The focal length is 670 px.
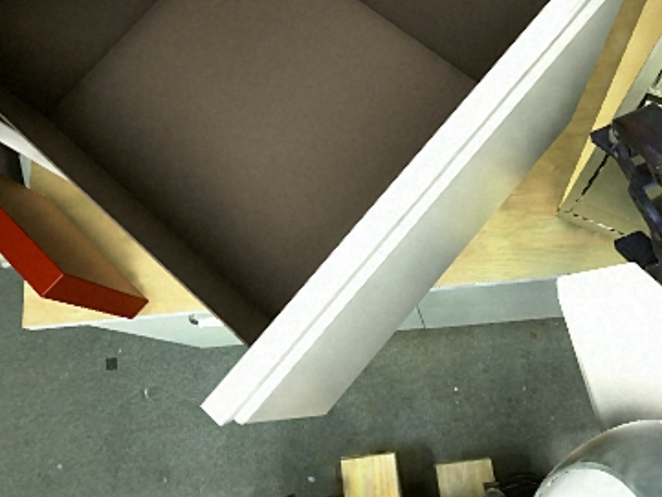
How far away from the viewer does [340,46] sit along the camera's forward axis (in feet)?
2.302

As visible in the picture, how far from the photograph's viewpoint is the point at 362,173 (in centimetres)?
66.7

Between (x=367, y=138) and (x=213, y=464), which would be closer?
(x=367, y=138)

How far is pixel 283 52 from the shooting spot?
2.335 ft

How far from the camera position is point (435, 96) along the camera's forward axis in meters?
0.671

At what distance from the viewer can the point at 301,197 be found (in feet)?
2.206

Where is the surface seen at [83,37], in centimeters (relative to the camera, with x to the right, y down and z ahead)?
(-26.0, -22.3, 70.7)

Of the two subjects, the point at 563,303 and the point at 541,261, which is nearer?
the point at 563,303

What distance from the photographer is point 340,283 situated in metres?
0.358

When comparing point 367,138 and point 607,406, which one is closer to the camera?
point 607,406

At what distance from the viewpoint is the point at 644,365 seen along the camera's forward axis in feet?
1.031

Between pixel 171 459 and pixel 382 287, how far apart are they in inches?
64.23

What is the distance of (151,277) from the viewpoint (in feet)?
3.532

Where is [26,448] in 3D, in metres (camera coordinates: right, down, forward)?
(-0.866, 0.567, 1.983)

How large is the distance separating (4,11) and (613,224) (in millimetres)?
771

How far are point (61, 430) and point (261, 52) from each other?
161.2 cm

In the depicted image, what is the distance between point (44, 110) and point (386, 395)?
4.320 feet

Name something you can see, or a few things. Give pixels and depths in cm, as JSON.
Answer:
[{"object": "red rectangular block", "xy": [4, 206], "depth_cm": 88.5}, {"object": "light grey drawer cabinet", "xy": [219, 68], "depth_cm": 72.0}]
